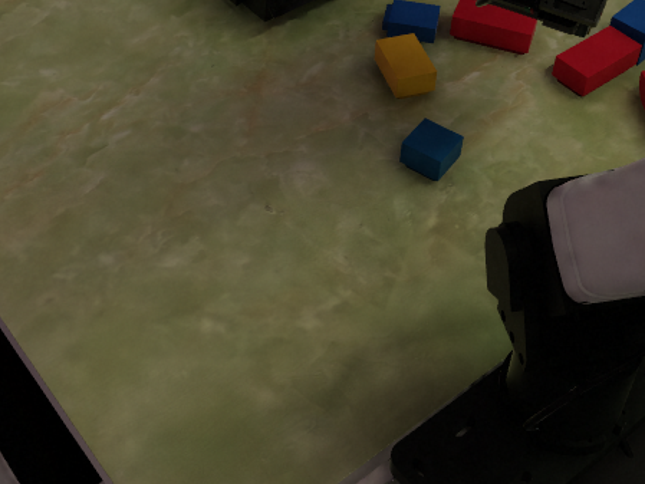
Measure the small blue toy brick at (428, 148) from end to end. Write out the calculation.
Actual span ~ 3.8 cm
Edges: (406, 136), (454, 162)
Span in the image = sqrt((454 - 406)**2 + (162 - 136)**2) = 55 px
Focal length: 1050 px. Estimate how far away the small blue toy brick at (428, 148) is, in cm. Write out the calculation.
Distance from the camera = focal length * actual span / span in the image = 1050 * 3.8 / 55 = 72.5 cm
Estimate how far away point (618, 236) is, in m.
0.432
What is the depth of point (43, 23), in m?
0.854
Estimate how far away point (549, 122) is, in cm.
77.8
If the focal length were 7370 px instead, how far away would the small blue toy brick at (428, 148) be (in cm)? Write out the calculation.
Distance from the camera = focal length * actual span / span in the image = 7370 * 3.8 / 55 = 509.2 cm
